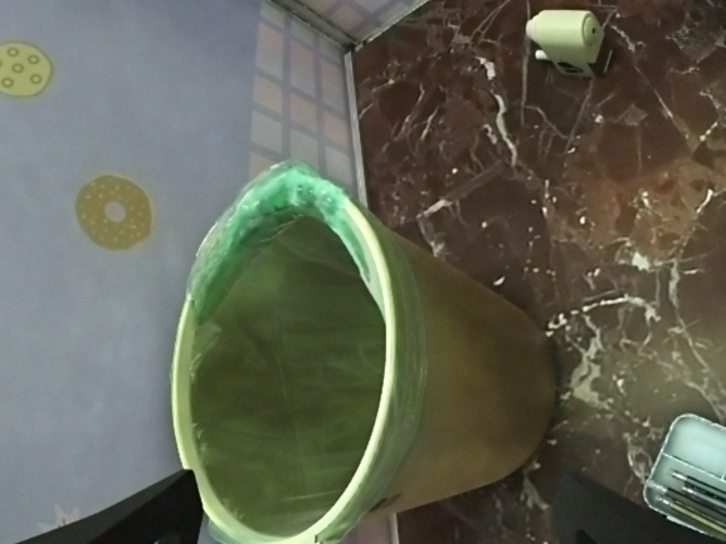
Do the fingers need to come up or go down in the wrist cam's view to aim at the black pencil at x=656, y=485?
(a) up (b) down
b
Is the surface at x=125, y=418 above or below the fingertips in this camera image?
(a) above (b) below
a
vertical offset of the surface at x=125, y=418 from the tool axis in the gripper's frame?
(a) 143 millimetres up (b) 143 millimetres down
b
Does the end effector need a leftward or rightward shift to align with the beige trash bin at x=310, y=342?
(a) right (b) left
b
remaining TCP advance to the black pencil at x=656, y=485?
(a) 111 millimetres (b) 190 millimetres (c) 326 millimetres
b
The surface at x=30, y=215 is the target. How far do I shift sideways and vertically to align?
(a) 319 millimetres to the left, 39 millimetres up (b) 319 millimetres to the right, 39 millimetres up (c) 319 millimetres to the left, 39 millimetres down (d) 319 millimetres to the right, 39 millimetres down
a
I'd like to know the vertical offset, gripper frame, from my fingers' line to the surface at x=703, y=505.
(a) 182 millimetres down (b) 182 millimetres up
a
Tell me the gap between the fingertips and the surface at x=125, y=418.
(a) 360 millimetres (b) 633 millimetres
a
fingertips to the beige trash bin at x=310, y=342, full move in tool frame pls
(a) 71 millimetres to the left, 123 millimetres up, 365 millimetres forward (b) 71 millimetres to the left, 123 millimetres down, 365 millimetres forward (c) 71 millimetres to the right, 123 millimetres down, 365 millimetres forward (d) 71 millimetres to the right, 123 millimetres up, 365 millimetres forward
b
